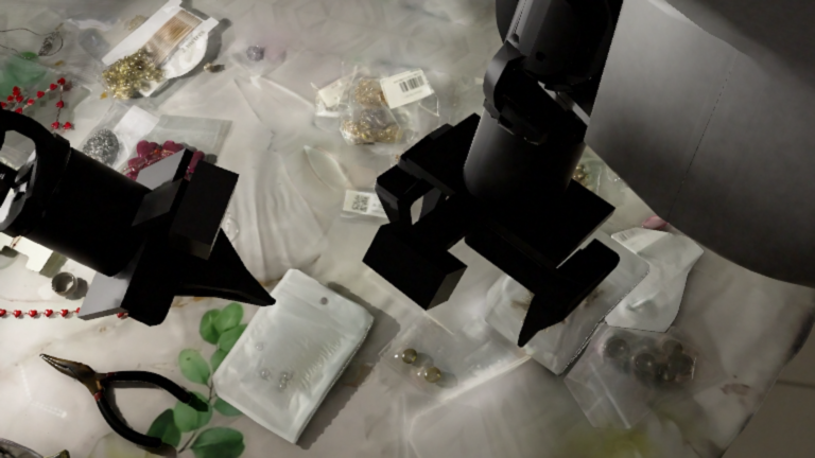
- Quick one: depth of the white pouch near column 302, row 334? A rough figure will do.
- 0.65m
- Quick one: depth of the clear bag near column 431, row 351? A rough figure will do.
- 0.65m
- I need the width of the clear bag near column 431, row 351. A rough figure will do.
- 0.07m
- The white pouch near column 302, row 334 — how wide is it in reality? A rough figure will do.
- 0.07m
